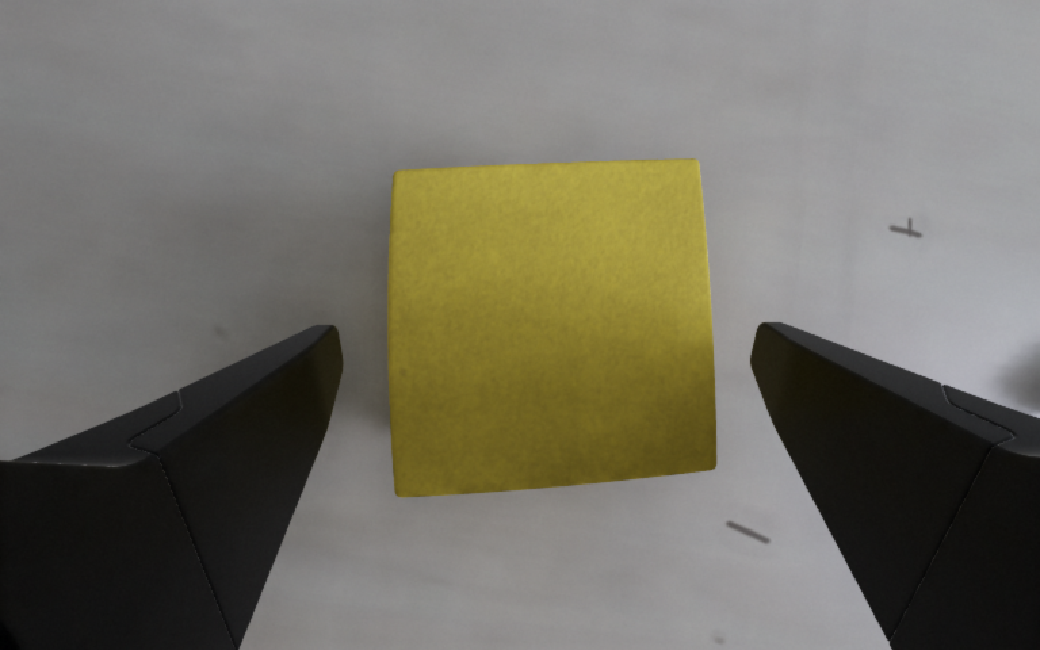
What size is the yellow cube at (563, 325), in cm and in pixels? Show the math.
True size ≈ 6.1 cm
Opposite edges: (387, 334), (712, 318)
Apparent size = √((712 - 387)² + (334 - 318)²) = 325 px
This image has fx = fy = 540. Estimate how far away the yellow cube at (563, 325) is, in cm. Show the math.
Distance from the camera = focal length · true size / apparent size = 540 · 6.1 / 325 = 10.1 cm
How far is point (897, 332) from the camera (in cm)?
16.9
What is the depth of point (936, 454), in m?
0.07
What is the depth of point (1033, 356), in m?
0.17
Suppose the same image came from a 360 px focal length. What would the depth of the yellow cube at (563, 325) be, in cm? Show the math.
Distance from the camera = focal length · true size / apparent size = 360 · 6.1 / 325 = 6.8 cm
